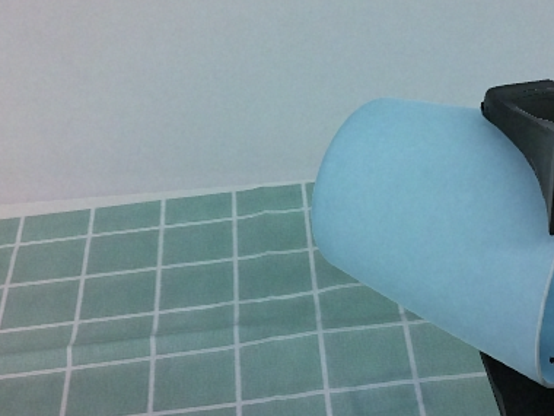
- What is the depth value of the point at (x=333, y=282) in m? A rough figure will do. Answer in JSON.
- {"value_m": 0.61}
- Hey, which is nearer the camera, the point at (x=209, y=9) or the point at (x=359, y=191)? Answer in JSON.
- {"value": "point at (x=359, y=191)"}
- If you stretched a string from the point at (x=468, y=187) straight to the point at (x=490, y=13), how long would it be in m? A rough figure will do. Answer in JSON.
- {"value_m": 0.36}
- depth of the point at (x=255, y=47)
Measure in m. A rough figure will do. Answer in JSON.
- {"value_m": 0.63}
- Looking at this photo, what's the depth of the point at (x=551, y=89) in m? A rough figure will do. Answer in JSON.
- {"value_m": 0.28}
- From where this photo was taken, how far away is the point at (x=468, y=187) in m? A rough figure will do. Answer in JSON.
- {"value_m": 0.28}
- How far is the point at (x=333, y=282) away from the point at (x=209, y=9) in m? A rough figure will do. Answer in JSON.
- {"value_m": 0.18}
